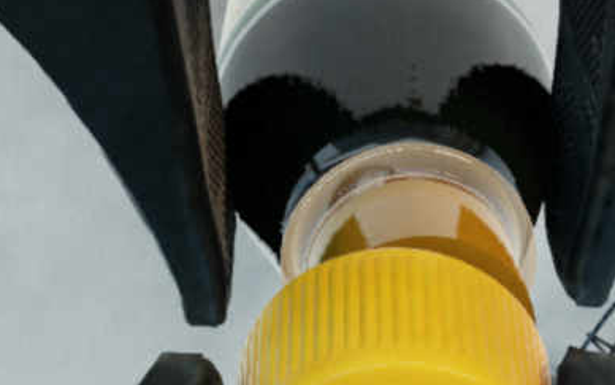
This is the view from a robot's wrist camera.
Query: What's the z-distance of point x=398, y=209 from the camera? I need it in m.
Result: 0.143 metres
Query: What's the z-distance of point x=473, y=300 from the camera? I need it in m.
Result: 0.117 metres
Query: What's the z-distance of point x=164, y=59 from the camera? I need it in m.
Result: 0.148 metres
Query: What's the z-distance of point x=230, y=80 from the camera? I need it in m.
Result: 0.192 metres
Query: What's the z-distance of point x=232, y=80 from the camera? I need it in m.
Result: 0.191 metres
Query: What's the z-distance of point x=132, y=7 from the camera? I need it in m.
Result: 0.141 metres
